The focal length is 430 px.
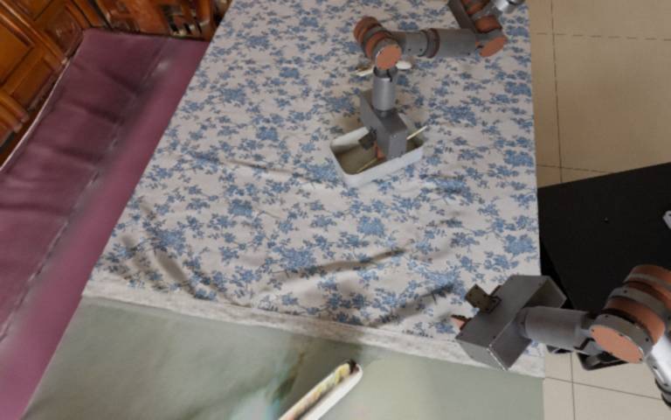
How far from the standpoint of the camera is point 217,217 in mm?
1044

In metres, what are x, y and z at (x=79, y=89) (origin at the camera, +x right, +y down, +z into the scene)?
(-0.903, -0.423, 1.503)

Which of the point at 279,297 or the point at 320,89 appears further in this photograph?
the point at 320,89

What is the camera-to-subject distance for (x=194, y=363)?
34.19 inches

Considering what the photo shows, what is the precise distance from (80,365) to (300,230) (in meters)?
0.538

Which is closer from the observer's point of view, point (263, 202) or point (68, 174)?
point (263, 202)

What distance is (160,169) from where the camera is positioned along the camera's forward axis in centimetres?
114.0

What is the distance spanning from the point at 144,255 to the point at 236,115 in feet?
1.510

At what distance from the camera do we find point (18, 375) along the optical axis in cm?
99.8

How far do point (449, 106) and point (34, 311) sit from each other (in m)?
1.199

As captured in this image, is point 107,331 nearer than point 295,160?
Yes

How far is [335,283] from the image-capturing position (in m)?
0.922

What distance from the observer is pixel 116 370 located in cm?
87.7

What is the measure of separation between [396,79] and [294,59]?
1.908ft

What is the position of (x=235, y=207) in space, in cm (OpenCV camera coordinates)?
(-24.6, -0.5, 105.1)

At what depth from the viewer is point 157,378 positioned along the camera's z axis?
0.861 m

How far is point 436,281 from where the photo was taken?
904mm

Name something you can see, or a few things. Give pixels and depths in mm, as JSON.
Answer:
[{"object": "rounded elongated block", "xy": [322, 398], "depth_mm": 738}]
